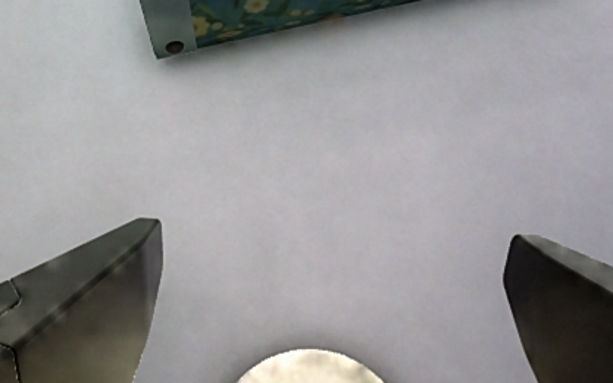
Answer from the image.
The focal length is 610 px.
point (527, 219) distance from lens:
8.0 in
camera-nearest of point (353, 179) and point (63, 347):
point (63, 347)
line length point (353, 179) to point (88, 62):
4.0 in
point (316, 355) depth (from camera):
6.8 in
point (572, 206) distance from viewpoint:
8.1 in
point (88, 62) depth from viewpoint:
8.3 in
